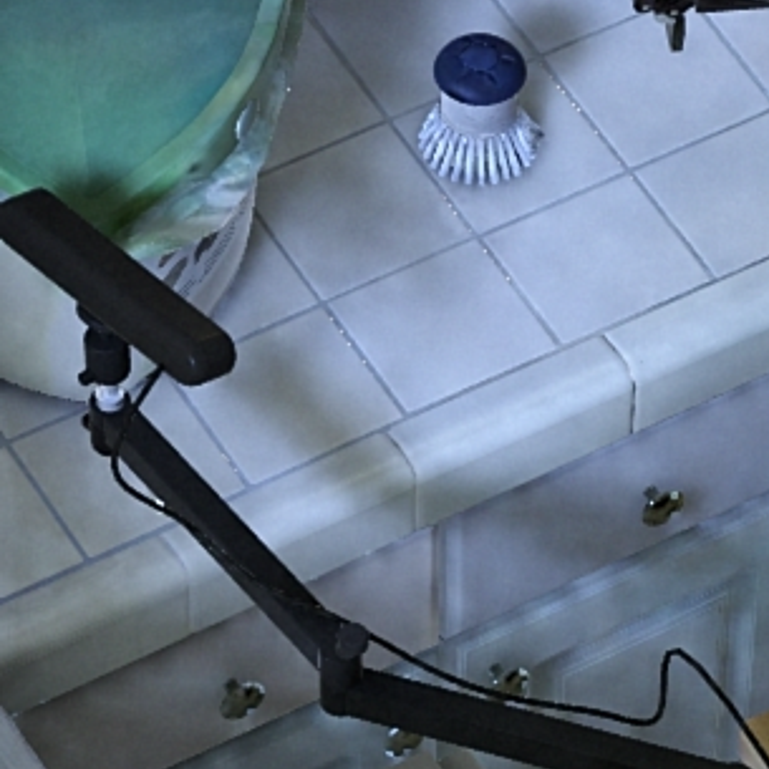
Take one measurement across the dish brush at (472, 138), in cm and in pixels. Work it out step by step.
True size ≈ 7.5 cm
Endpoints: (419, 137), (536, 141)
Apparent size = √((536 − 419)² + (141 − 137)²) = 117 px
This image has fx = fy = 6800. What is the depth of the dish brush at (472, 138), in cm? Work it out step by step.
Distance = focal length × true size ÷ apparent size = 6800 × 7.5 ÷ 117 = 435.9 cm
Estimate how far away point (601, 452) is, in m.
4.284
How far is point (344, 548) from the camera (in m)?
4.180
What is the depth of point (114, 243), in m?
3.905
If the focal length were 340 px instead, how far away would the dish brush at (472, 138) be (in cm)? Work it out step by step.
Distance = focal length × true size ÷ apparent size = 340 × 7.5 ÷ 117 = 21.8 cm
